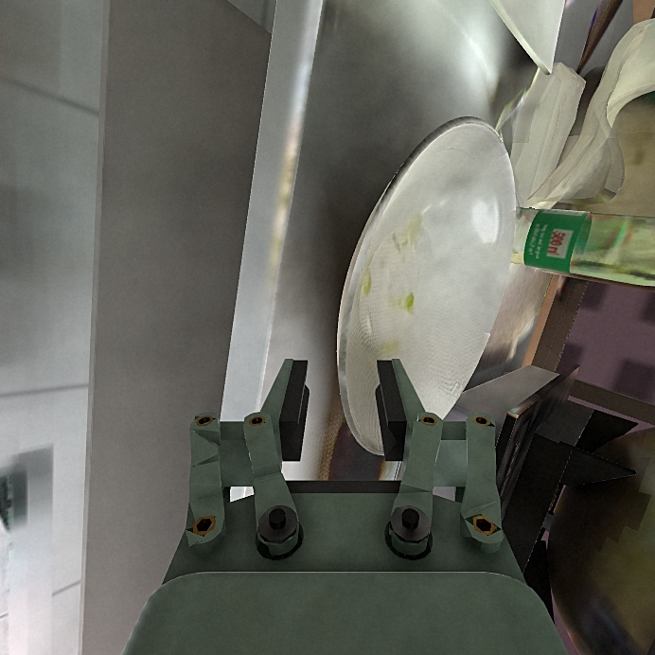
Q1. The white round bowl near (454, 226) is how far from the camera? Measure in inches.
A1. approximately 12.2 inches

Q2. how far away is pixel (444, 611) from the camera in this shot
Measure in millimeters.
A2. approximately 70 millimeters

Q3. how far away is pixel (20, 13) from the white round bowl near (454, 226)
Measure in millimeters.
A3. approximately 851 millimeters

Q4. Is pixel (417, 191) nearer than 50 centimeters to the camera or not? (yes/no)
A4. yes

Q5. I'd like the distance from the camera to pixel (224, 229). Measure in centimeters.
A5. approximately 82.3 centimeters

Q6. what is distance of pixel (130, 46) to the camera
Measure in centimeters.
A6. approximately 61.7 centimeters

